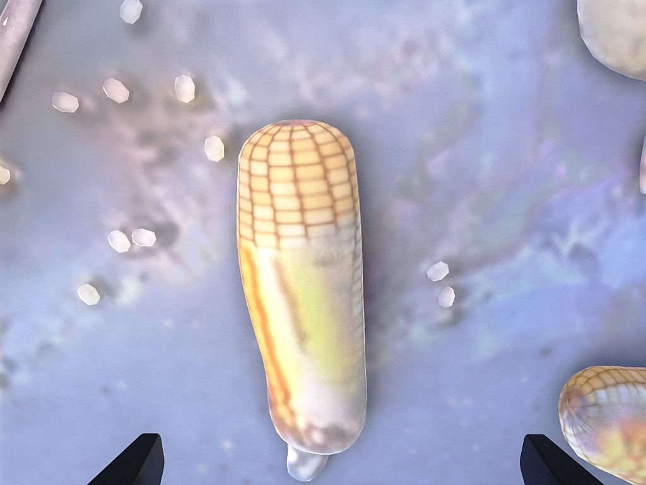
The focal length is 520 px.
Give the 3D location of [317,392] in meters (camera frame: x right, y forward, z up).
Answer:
(-0.002, 0.191, -0.055)

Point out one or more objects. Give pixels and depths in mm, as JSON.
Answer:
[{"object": "ear", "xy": [308, 361], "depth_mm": 186}]

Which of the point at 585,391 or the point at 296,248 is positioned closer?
the point at 296,248

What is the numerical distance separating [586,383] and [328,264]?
120 millimetres

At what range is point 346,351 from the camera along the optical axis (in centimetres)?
18.8

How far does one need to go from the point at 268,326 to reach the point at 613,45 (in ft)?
0.473

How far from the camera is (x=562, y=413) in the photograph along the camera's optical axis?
21.4 centimetres

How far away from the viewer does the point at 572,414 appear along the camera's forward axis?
0.679ft

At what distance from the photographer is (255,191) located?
0.170 m

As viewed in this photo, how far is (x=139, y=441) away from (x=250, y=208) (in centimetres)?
8.1

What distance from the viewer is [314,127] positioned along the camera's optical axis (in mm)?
169

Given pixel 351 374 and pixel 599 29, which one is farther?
pixel 351 374

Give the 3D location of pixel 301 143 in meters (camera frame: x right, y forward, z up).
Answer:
(-0.007, 0.164, 0.031)

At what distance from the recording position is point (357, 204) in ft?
0.585

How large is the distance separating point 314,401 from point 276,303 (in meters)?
0.042

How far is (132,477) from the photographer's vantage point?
10.6 centimetres

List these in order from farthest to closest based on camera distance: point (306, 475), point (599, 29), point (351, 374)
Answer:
point (306, 475) > point (351, 374) > point (599, 29)

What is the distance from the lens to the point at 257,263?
17.8 cm
